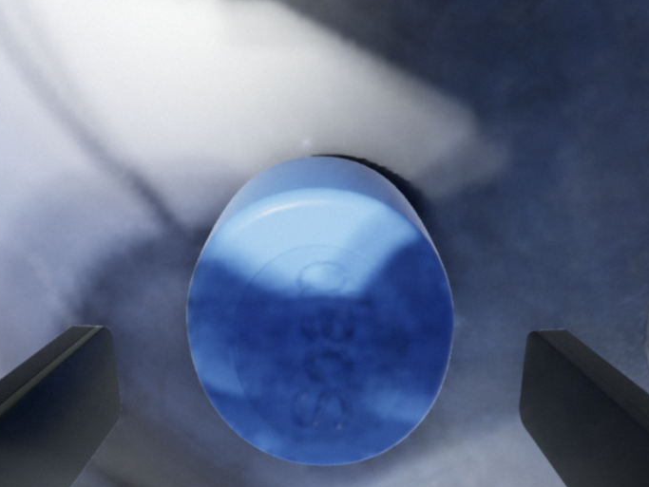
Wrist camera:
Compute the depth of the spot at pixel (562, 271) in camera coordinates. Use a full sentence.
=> Judging by eye, the spot at pixel (562, 271) is 113mm from the camera.
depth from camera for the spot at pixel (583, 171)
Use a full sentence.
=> The estimated depth of the spot at pixel (583, 171) from the camera is 100mm.
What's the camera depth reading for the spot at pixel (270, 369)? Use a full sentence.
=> The spot at pixel (270, 369) sits 90mm from the camera.
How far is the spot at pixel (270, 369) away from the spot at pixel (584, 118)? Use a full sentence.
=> The direct distance between the spot at pixel (270, 369) and the spot at pixel (584, 118) works out to 88mm.
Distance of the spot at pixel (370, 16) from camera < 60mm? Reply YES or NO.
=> NO
